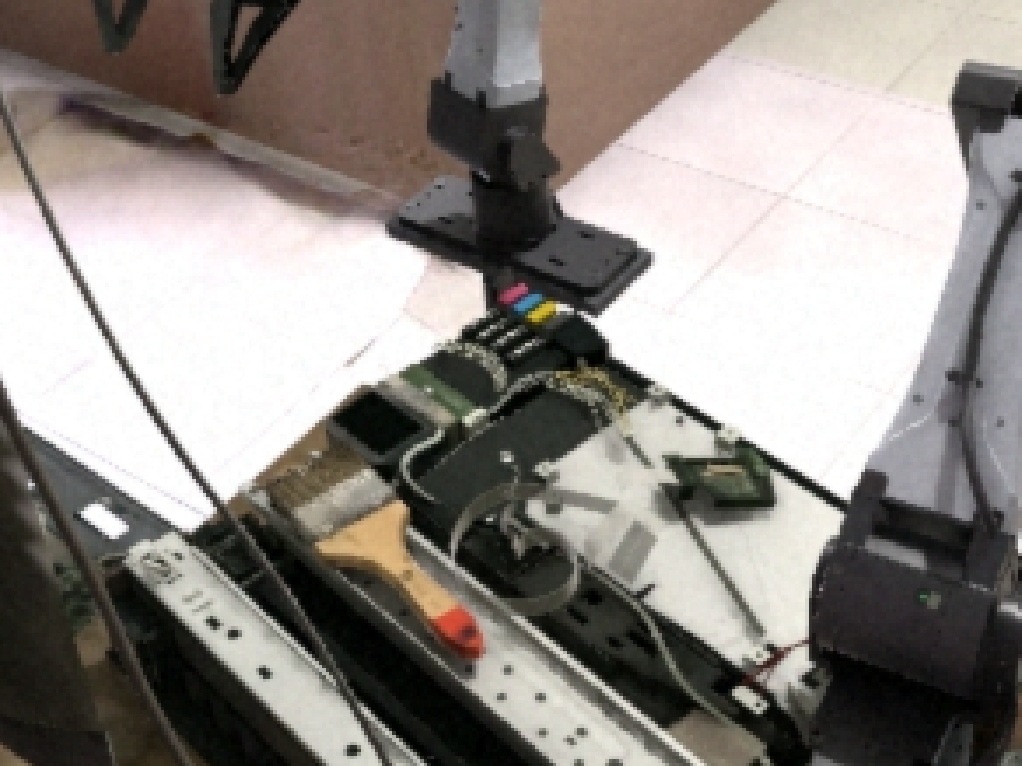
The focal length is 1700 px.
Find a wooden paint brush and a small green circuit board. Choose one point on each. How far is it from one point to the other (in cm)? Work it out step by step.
Wooden paint brush: pixel (337, 508), depth: about 103.4 cm
Small green circuit board: pixel (743, 494), depth: about 101.0 cm
Difference in the image plane: about 24.2 cm
Depth difference = 103.4 - 101.0 = 2.4 cm
Distance = sqrt(difference in the image plane^2 + depth difference^2) = sqrt(24.2^2 + 2.4^2) = 24.3 cm
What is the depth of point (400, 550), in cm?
100.4
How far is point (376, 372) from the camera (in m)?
2.249
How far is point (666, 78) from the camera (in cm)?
268.4
